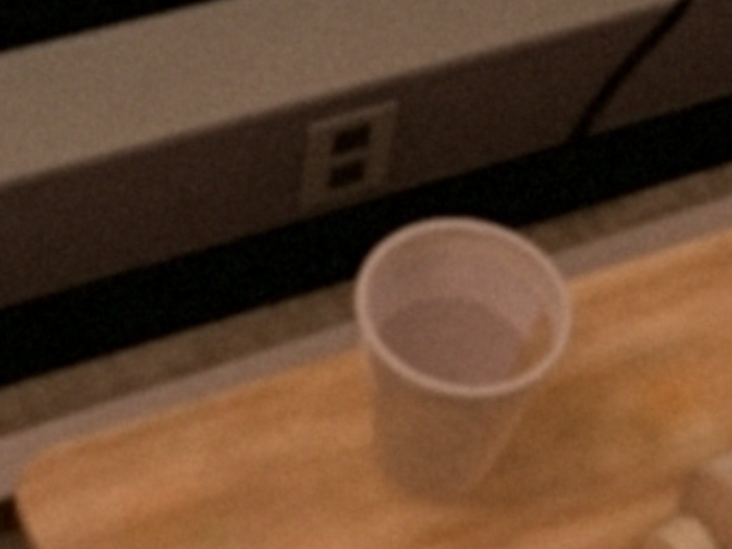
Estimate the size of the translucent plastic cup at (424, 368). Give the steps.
Actual size ≈ 13.3 cm
Edge pixels: (374, 447), (512, 233)
Size in the image = √((512 - 374)² + (447 - 233)²) = 255 px
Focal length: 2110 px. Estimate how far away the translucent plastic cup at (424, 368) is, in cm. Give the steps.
Depth = focal length × actual size / size in the image = 2110 × 13.3 / 255 = 110.1 cm
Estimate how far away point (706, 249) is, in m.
1.217
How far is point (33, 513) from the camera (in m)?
1.054
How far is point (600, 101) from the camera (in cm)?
166.3
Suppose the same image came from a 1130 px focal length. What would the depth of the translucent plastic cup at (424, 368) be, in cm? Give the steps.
Depth = focal length × actual size / size in the image = 1130 × 13.3 / 255 = 58.9 cm
